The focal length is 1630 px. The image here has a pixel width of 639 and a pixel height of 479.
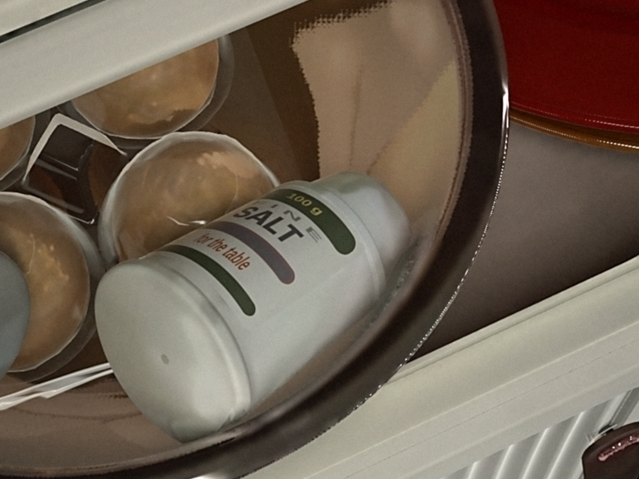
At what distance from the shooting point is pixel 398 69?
40.7 centimetres

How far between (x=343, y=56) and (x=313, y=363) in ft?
0.292

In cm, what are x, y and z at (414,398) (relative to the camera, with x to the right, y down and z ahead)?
(2.2, 3.7, 37.6)

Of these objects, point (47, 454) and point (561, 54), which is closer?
point (47, 454)

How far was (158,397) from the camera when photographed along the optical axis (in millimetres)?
353

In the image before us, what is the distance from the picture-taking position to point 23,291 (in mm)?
347

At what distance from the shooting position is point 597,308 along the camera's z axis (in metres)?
0.386

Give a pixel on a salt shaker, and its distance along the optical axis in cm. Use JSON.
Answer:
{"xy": [249, 313], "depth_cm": 33.4}

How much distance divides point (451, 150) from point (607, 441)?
15.6 centimetres

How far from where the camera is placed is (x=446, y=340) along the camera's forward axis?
427 millimetres

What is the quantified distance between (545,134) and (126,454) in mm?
152

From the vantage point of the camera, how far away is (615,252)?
0.436 metres

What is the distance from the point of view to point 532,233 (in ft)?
1.439

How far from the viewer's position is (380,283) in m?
0.361

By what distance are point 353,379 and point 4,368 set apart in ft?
0.254

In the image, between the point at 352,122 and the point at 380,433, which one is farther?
the point at 352,122

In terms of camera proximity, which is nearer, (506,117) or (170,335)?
(170,335)

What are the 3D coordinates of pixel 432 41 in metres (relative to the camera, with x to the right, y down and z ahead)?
(0.027, -0.047, 0.389)
